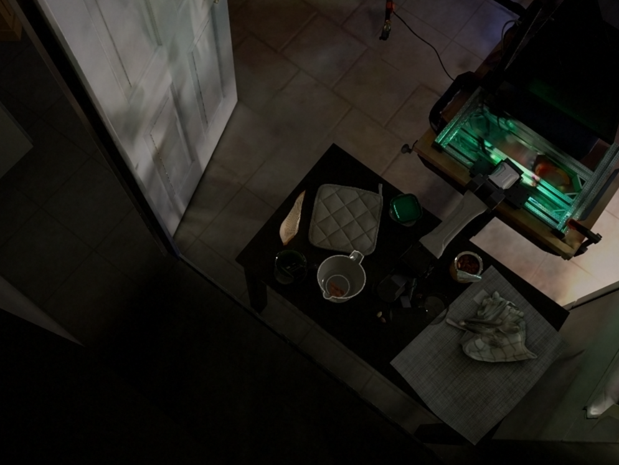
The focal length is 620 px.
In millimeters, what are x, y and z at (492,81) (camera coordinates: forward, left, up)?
(2037, -605, 499)

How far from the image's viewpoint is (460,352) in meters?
1.812

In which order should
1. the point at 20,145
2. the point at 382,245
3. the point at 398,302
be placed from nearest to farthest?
the point at 398,302, the point at 382,245, the point at 20,145

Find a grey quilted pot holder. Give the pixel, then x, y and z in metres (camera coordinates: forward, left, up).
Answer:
(338, 229), at (1.895, -0.089, 0.011)

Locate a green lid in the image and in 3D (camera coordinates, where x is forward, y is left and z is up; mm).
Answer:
[406, 208], at (1905, -301, 74)

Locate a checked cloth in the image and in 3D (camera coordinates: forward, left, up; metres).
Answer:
(490, 306), at (1.823, -0.536, -0.220)

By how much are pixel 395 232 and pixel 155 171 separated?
85.9 centimetres

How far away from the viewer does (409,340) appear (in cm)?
181.7

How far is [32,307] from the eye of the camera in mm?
2363

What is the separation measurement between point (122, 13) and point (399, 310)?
100.9 centimetres

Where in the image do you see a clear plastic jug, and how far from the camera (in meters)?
(352, 274), 1.844 meters

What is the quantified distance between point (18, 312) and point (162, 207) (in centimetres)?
65.6

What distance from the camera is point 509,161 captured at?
1.813 m

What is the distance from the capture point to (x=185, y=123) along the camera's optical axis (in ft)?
7.458

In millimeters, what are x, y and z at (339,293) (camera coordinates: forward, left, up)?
(1839, -88, -183)

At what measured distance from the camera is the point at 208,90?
2397 millimetres

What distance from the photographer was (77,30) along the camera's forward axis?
1335 mm

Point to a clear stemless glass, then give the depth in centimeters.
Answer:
(433,304), 184.3 centimeters

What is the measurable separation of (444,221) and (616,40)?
1.173 m

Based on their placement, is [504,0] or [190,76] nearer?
[504,0]

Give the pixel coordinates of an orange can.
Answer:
(462, 277)

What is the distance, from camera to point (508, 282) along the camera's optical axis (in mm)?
1886

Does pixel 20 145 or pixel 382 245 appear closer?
pixel 382 245
